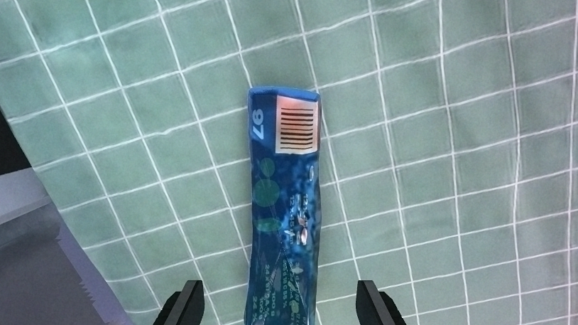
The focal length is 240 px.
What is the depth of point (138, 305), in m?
0.227
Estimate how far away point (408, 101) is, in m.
0.185
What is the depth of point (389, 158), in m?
0.197
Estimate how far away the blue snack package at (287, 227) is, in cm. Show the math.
Actual size ≈ 4.8 cm
Edge pixels: (252, 227), (320, 228)
Apparent size = sqrt((320 - 252)^2 + (228 - 227)^2) = 68 px
Depth = focal length * actual size / apparent size = 240 * 4.8 / 68 = 16.9 cm
